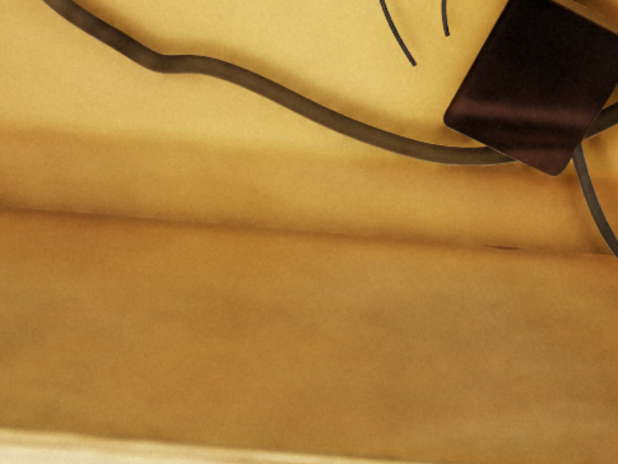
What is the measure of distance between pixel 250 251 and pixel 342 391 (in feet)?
0.197

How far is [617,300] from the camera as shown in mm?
221

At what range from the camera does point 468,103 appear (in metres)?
0.211

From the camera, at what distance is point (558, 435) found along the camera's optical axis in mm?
177

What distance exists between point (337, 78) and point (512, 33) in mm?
45

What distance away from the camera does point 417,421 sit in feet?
0.593

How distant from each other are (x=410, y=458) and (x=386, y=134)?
8.4cm

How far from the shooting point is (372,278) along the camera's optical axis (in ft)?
0.749

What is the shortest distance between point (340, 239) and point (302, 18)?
55mm

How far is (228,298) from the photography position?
21.9cm

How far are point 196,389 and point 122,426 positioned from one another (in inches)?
0.64

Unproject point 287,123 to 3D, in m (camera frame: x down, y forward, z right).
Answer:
(-0.026, 0.237, -0.005)

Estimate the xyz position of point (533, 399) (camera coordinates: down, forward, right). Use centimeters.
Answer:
(3.3, 18.7, 4.4)

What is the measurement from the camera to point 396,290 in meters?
0.224

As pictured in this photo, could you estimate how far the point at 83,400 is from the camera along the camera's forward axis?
186 mm

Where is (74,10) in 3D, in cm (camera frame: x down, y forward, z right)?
(-4.9, 22.6, -5.1)

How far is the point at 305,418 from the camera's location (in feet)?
0.595

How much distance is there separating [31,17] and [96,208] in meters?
0.049
